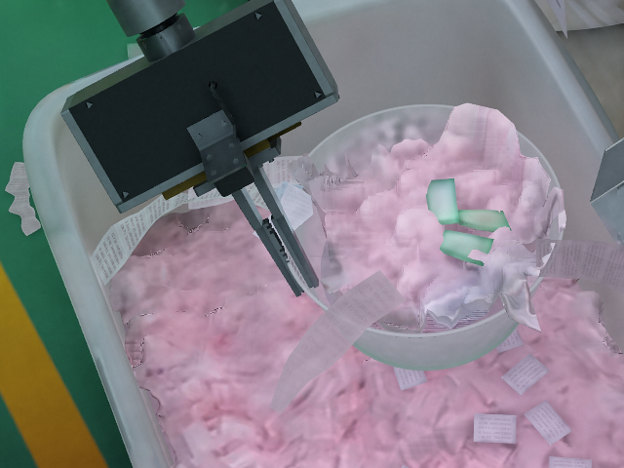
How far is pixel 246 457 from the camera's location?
1507 mm

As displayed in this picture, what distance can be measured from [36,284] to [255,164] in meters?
0.537

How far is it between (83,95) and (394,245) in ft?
0.750

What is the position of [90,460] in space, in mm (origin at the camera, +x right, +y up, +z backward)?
(-185, -189, -1736)

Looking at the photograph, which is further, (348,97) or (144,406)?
(348,97)

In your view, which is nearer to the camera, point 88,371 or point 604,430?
point 604,430

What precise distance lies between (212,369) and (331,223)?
22.5cm

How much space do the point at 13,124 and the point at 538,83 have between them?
1.846ft

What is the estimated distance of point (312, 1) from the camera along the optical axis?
1.593 metres

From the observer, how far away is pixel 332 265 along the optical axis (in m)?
1.406

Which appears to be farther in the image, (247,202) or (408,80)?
(408,80)

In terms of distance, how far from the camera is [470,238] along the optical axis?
138.1 centimetres

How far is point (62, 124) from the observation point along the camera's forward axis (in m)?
1.540

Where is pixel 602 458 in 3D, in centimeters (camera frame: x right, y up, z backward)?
(20.8, -16.1, -149.5)

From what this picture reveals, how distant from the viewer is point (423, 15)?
1.615 meters

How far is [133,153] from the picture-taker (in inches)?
52.62

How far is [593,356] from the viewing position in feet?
5.016
